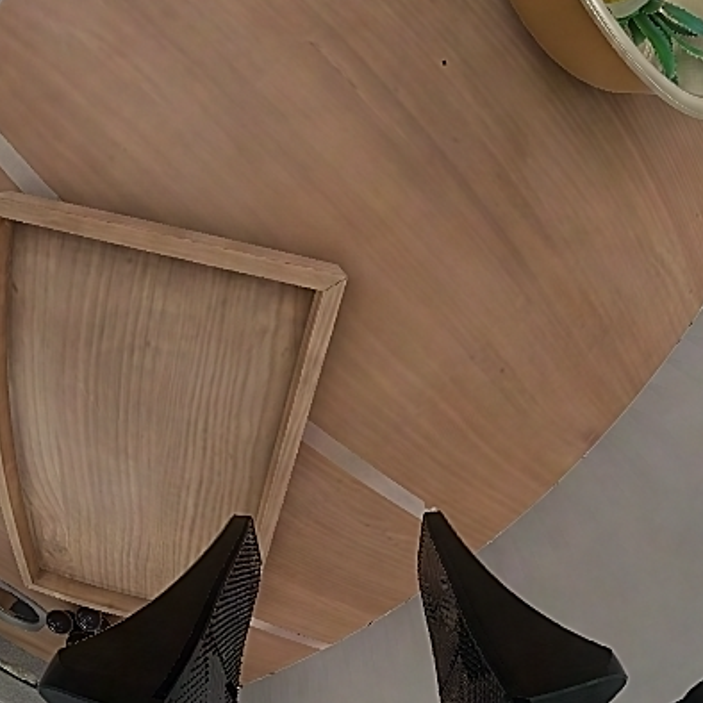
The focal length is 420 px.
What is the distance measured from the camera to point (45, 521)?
203 millimetres

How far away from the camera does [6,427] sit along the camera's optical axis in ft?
0.554

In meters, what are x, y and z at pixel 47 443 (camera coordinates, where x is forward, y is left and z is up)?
(0.183, 0.159, -0.055)

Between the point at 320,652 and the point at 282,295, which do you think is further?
the point at 320,652

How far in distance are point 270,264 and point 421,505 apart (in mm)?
180

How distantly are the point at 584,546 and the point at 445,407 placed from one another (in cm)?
14.0

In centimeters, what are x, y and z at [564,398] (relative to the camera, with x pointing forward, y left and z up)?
(24.5, -13.4, -3.3)

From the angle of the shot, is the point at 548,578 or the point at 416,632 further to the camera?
the point at 416,632

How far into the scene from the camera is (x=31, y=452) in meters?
0.183

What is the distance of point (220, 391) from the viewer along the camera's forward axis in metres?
0.188

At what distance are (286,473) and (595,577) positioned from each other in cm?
19.8

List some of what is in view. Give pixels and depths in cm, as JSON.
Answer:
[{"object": "wooden tray", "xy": [81, 327], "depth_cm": 16.4}]

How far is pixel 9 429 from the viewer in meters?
0.173

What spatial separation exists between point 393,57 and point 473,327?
0.446 ft

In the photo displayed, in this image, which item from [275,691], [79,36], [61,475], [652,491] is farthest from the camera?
[275,691]

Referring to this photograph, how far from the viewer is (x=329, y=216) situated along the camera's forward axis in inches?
6.93

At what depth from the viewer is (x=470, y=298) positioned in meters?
0.204

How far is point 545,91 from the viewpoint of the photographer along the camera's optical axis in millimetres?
169
